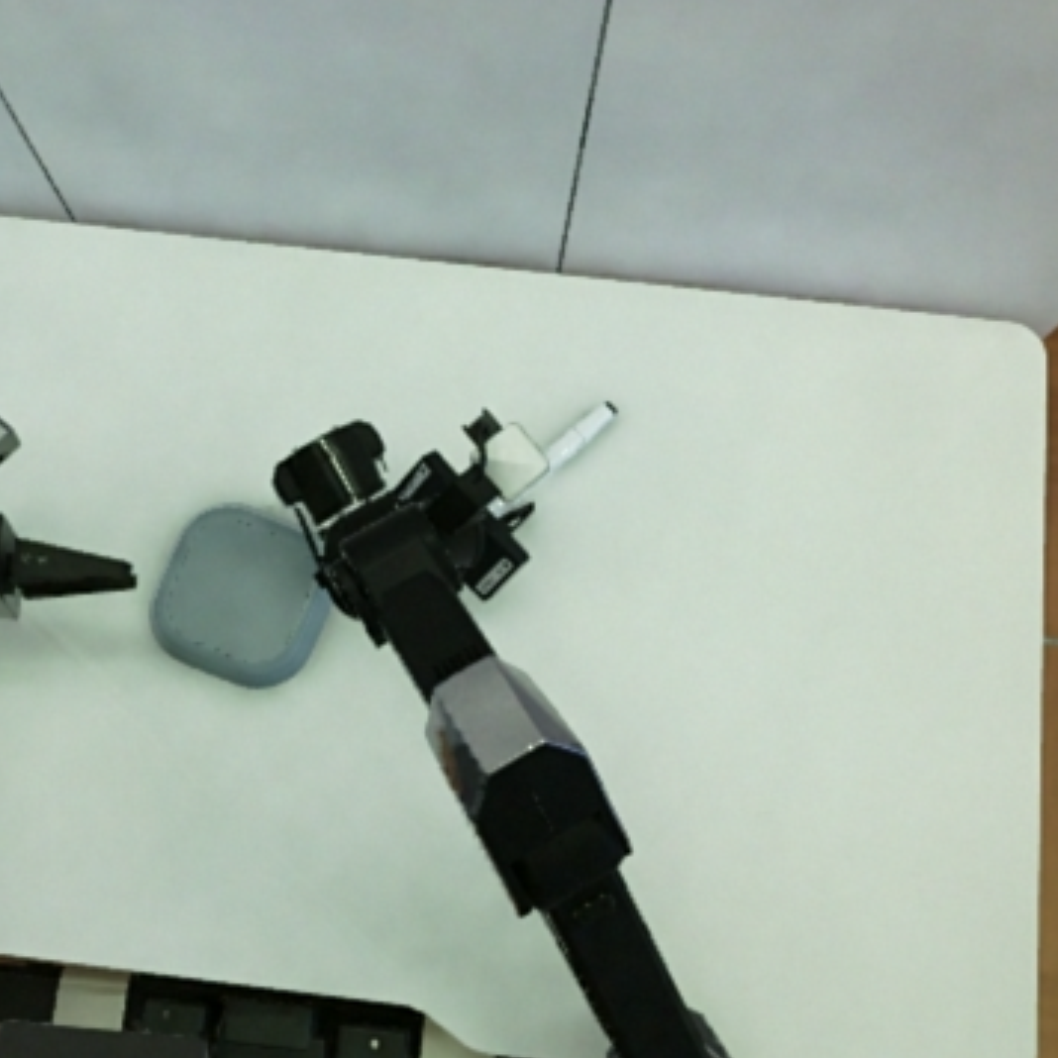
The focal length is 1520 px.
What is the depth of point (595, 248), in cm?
118.2
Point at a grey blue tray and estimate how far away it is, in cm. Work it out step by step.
Position in the image: (224, 598)
Edges: (212, 674), (276, 514)
Span in the image = sqrt((276 - 212)^2 + (674 - 514)^2) = 172 px
Real span ≈ 13.0 cm
Distance from the camera = focal length * real span / span in the image = 1520 * 13.0 / 172 = 114.9 cm
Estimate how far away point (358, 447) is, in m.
1.003
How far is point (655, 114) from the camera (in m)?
0.968
